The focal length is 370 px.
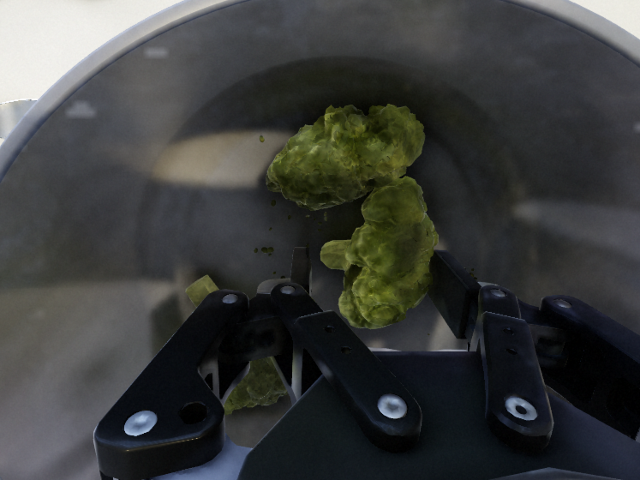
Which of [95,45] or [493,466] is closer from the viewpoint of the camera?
[493,466]

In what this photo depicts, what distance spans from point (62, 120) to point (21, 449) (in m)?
0.097

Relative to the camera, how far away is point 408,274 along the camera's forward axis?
15.5cm

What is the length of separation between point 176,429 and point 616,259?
0.143m

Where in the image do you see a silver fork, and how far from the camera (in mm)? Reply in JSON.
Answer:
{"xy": [0, 121], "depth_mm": 178}

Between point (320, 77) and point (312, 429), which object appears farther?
point (320, 77)

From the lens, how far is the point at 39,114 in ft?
0.221

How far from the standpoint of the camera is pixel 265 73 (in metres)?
0.146

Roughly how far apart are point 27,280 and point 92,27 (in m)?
0.132

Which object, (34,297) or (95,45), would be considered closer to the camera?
(34,297)

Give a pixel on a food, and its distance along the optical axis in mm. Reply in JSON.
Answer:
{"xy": [390, 280], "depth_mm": 152}

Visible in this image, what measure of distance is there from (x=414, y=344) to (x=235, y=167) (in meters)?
0.136

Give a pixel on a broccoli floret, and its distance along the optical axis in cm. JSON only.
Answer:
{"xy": [385, 136], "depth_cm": 14.3}

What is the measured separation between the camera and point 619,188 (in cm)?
11.3

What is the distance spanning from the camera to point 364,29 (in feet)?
0.336

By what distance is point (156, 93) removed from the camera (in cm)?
10.1

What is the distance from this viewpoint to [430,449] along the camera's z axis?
2.91 inches

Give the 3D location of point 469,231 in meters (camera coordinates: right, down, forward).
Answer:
(0.075, -0.005, 0.189)

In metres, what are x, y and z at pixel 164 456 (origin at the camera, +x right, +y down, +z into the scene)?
(-0.029, 0.040, 0.071)

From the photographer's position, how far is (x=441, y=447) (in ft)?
0.244
